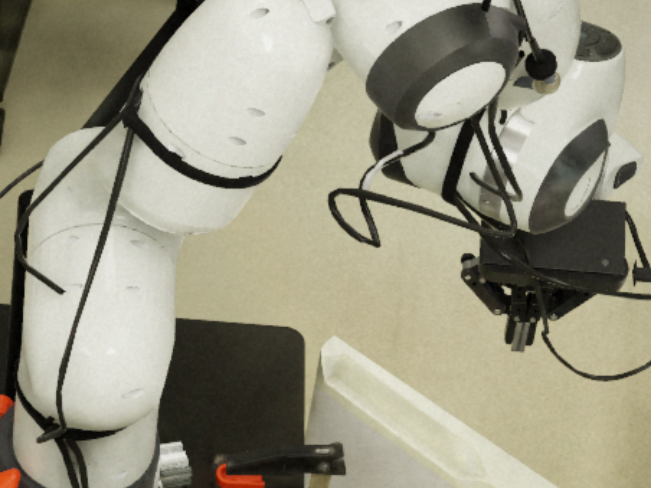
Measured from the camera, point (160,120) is 2.07 meters away.
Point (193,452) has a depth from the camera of 2.60 meters.
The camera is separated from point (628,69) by 4.26 meters.
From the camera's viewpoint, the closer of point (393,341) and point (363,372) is point (363,372).
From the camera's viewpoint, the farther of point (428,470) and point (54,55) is point (54,55).
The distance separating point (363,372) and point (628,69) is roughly 1.65 meters.
